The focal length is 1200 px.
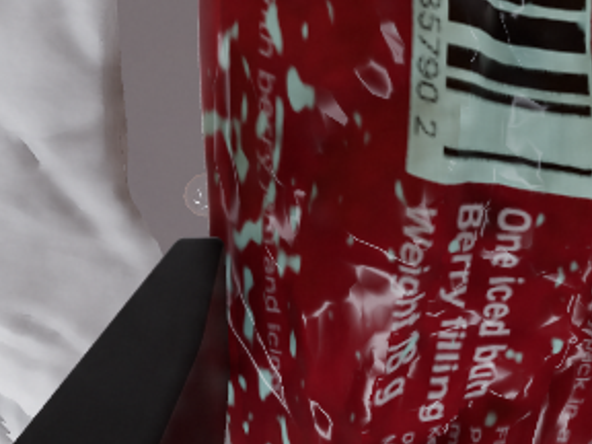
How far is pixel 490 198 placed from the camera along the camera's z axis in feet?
0.321

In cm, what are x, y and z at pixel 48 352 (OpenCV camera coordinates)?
(-3.3, 1.7, 16.3)

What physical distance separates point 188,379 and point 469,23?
0.113 feet

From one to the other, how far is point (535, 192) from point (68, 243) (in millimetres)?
76

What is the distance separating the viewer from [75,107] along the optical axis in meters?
0.154

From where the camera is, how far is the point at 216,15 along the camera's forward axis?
0.098 meters

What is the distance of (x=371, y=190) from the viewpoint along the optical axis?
96 millimetres

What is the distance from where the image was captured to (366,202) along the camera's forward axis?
0.316ft

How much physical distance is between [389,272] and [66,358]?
7.9 cm

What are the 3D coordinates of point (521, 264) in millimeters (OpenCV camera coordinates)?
(19, 4, 99)

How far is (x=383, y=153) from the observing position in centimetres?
9.5

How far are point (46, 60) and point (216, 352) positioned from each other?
6.5 centimetres

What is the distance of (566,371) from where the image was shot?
3.96 inches

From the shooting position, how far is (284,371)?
0.106 meters

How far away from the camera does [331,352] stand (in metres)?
0.102

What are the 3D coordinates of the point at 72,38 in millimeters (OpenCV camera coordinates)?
(-28, -23, 153)
